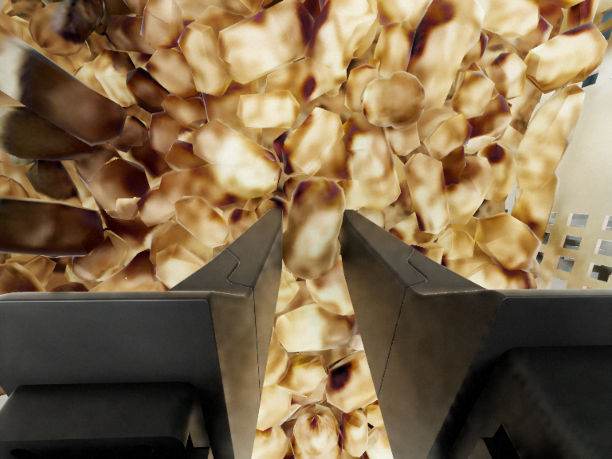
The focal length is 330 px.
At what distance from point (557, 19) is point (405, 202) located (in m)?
0.137

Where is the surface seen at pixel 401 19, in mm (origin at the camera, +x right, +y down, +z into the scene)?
(43, -95, 148)

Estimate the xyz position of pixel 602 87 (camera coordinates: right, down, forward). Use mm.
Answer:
(145, -70, 160)

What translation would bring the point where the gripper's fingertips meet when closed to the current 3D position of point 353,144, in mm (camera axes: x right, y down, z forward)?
(21, -38, 41)

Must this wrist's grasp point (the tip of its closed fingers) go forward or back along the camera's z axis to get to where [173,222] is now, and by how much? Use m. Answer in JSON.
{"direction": "forward", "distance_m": 0.041}

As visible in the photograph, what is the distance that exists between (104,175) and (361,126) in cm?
12.5

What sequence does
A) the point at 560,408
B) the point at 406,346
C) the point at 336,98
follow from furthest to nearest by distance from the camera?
1. the point at 336,98
2. the point at 406,346
3. the point at 560,408

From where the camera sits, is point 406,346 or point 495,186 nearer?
point 406,346

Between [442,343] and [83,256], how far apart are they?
0.577 feet

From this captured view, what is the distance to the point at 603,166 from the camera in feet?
0.483

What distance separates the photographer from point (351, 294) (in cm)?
9.9

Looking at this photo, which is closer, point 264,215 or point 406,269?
point 406,269

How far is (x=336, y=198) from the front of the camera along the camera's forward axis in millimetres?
100

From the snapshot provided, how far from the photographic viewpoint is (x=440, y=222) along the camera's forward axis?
14.6 centimetres

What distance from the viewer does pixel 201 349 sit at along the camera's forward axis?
0.041 metres

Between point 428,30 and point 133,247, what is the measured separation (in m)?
0.185

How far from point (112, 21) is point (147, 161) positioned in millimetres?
74

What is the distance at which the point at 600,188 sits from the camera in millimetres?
149

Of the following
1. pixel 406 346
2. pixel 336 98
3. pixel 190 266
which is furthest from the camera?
pixel 336 98

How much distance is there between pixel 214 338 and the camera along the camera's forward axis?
0.132 ft

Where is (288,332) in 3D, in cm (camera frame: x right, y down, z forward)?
(-0.7, 4.4, 13.9)

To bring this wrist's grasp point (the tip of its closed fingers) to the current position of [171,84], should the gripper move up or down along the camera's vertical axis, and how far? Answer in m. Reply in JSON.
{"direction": "up", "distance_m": 0.068}

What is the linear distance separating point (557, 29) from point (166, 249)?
0.793 feet

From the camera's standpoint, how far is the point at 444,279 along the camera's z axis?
6.6 centimetres

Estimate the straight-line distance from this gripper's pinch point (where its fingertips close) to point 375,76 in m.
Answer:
0.083

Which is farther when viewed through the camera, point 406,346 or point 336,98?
point 336,98

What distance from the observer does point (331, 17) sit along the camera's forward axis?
5.47 inches
